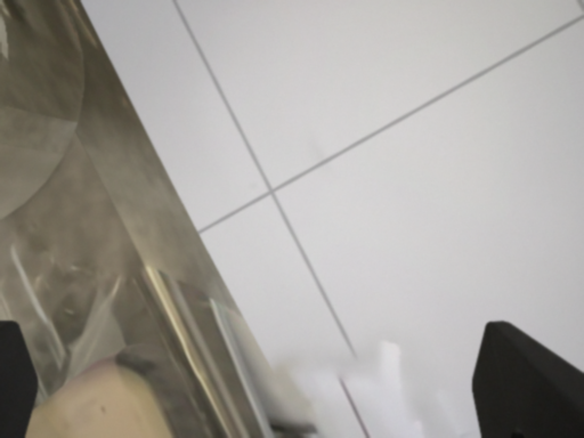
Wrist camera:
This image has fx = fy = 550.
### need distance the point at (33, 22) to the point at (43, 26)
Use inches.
About 0.5 inches.

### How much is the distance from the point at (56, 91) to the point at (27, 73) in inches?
About 1.5 inches.

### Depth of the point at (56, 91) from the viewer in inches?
About 20.9 inches.

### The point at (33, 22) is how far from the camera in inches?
About 20.2 inches.

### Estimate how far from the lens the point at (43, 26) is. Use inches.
About 20.7 inches.

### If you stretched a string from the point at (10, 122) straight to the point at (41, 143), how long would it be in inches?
About 1.8 inches.

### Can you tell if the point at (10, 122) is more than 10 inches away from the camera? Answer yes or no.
Yes.

